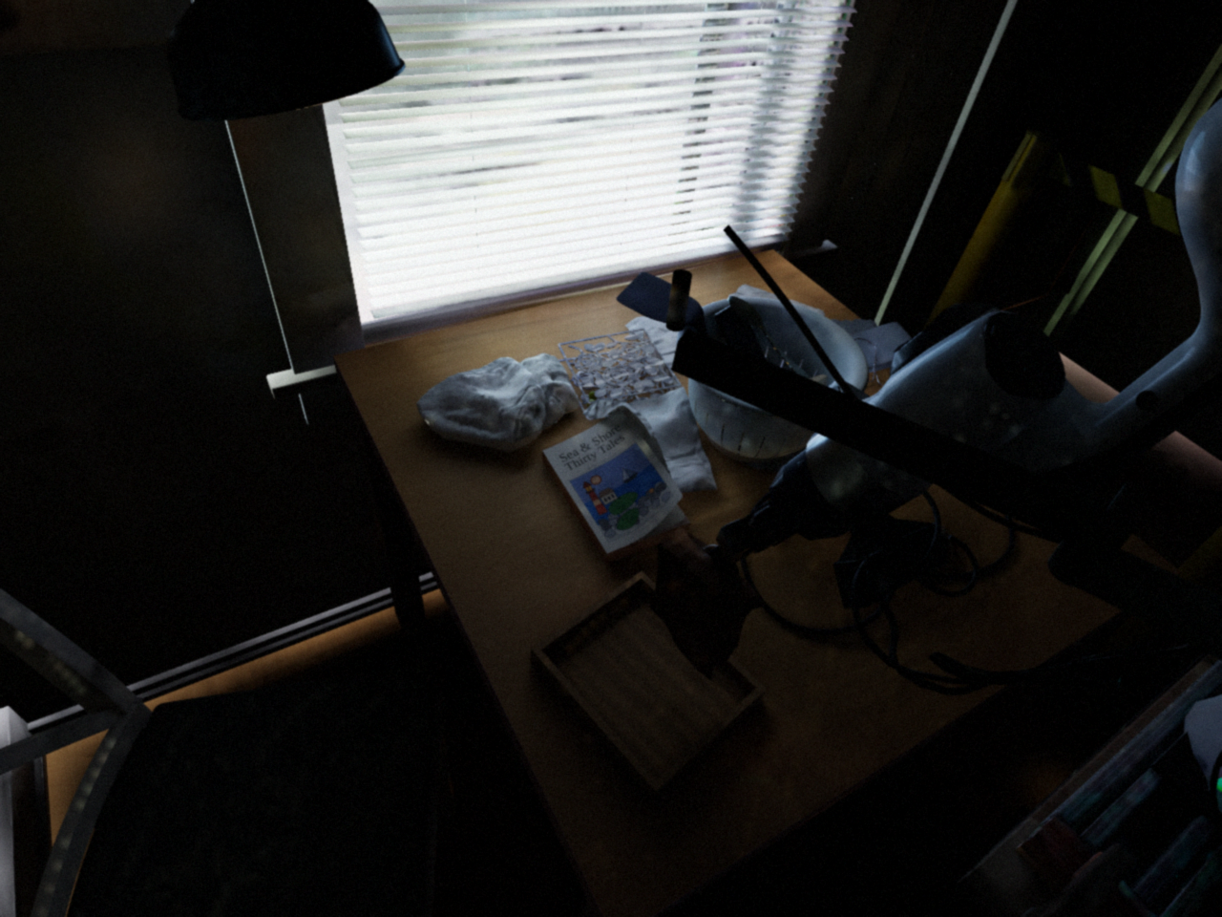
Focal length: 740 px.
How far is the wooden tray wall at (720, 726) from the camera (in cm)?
80.2
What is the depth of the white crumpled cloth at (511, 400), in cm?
111.5
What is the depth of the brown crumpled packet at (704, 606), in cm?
77.5
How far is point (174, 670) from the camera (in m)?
1.515
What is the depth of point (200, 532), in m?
1.319
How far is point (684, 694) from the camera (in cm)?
81.6
